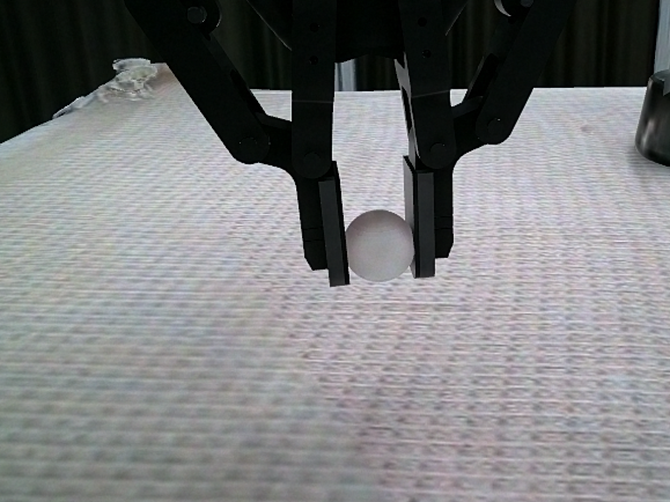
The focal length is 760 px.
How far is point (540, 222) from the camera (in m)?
0.420
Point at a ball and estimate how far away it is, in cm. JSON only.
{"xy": [368, 256], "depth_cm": 23.8}
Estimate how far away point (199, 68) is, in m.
0.212
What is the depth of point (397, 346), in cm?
30.6
